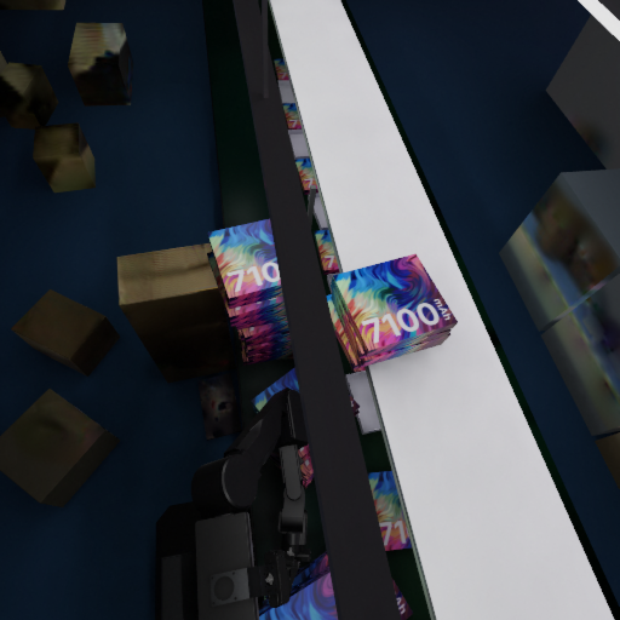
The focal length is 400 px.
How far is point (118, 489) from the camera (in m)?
2.131
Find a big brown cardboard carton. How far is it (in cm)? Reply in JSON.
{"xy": [154, 286], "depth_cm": 171.0}
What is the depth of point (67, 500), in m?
2.070
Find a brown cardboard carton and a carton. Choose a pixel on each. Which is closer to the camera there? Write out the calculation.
Brown cardboard carton: at (84, 329), depth ≈ 228.1 cm
Carton: at (59, 430), depth ≈ 203.0 cm
Comparison: 203.0 < 228.1
Closer to the camera: carton
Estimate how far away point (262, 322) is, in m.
1.374
